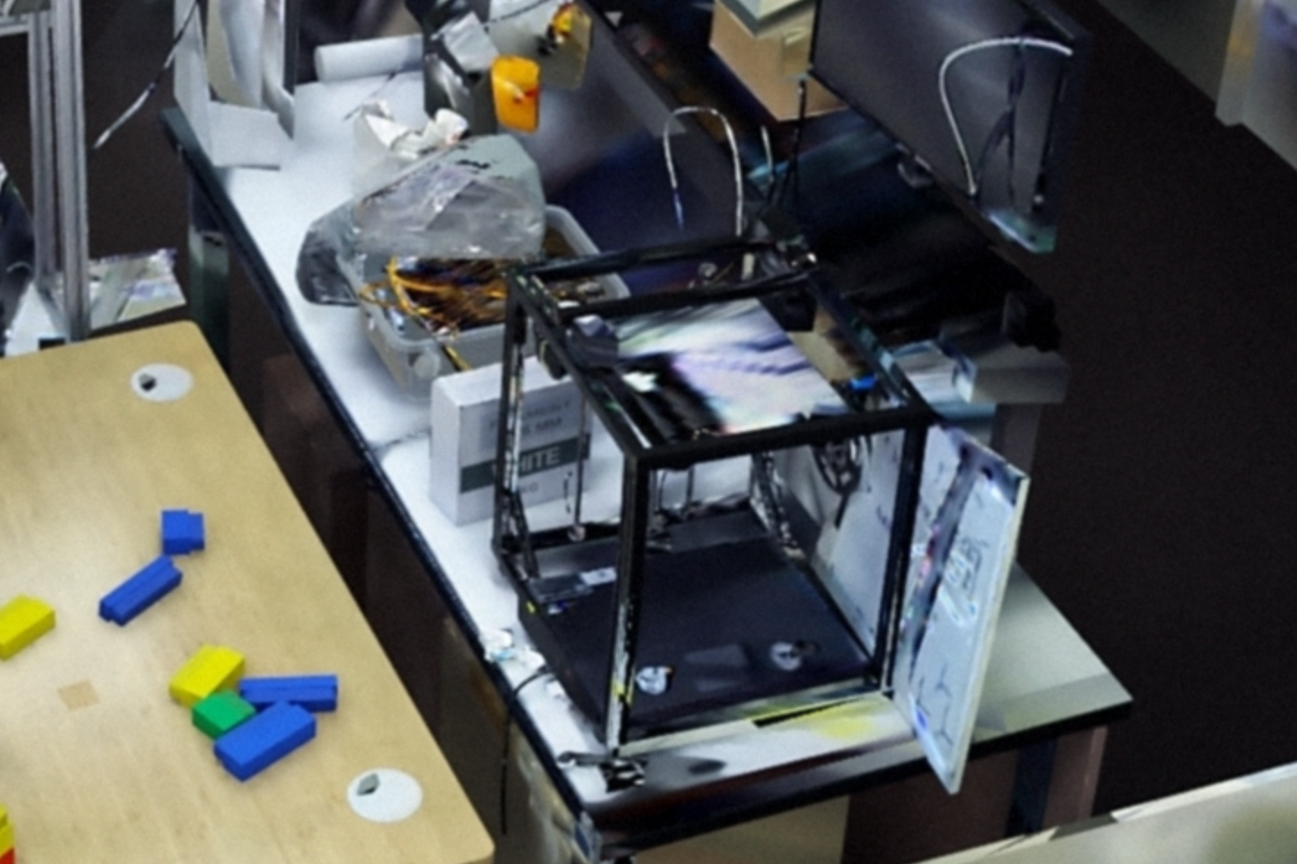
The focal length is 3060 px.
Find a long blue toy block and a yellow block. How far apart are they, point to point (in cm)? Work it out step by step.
Long blue toy block: at (257, 742), depth ≈ 389.3 cm
Yellow block: at (193, 676), depth ≈ 399.5 cm
Gap in the image plane ≈ 11.4 cm
Depth gap = 399.5 - 389.3 = 10.2 cm
Distance = √(gap in the image plane² + depth gap²) = √(11.4² + 10.2²) = 15.3 cm
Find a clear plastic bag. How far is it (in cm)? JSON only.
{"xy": [396, 218], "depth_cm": 434.6}
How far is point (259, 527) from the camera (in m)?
4.309
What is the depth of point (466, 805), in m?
3.854
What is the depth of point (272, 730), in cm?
391.4
